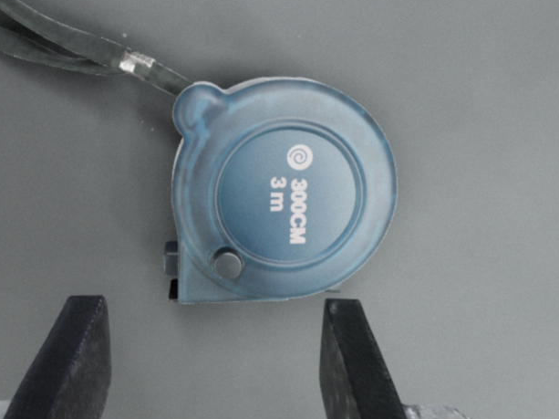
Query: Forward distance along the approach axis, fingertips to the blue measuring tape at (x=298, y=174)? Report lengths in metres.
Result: 0.028 metres.
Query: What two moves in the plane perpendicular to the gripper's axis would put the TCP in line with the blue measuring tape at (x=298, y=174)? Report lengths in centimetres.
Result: Right: 2.2 centimetres / up: 2.6 centimetres.
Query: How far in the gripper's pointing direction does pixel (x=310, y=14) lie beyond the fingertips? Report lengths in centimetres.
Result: 6.8 centimetres.
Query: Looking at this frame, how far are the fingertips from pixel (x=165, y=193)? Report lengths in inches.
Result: 2.3 inches.
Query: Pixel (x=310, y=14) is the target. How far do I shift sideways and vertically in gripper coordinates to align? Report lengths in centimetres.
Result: Right: 2.9 centimetres / up: 6.3 centimetres.
